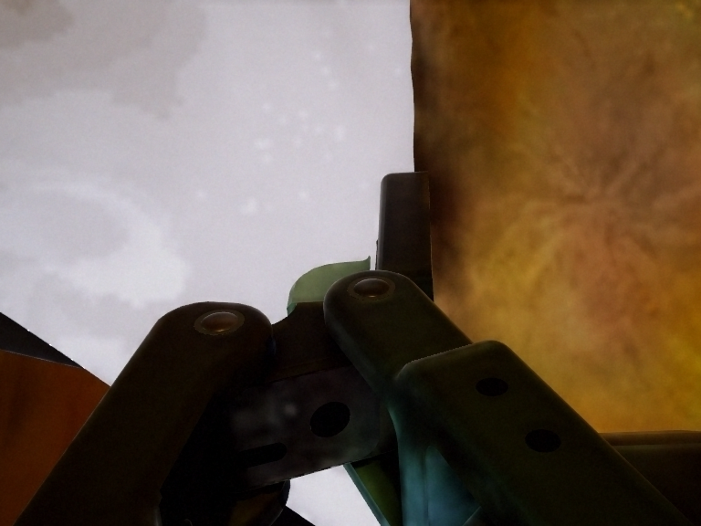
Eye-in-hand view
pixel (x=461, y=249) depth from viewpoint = 6.4 inches
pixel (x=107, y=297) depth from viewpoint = 9.9 inches
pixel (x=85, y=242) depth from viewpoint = 9.8 inches
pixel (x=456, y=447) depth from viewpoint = 3.5 inches
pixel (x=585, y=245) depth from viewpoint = 6.3 inches
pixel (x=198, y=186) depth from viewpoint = 9.7 inches
